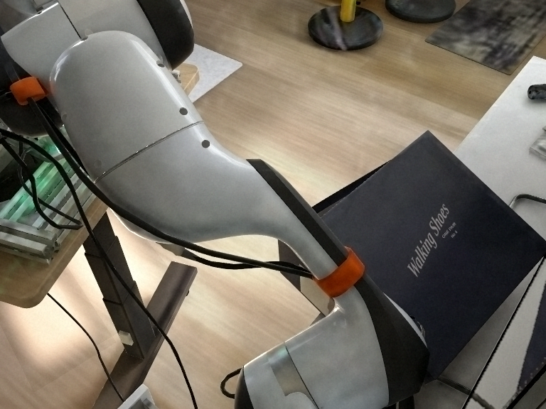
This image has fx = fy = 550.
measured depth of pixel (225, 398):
1.46 m
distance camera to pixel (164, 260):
1.76 m
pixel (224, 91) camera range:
2.38 m
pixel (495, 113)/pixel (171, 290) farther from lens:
pixel (171, 290)
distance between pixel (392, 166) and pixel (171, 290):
0.90 m
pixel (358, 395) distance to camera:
0.47 m
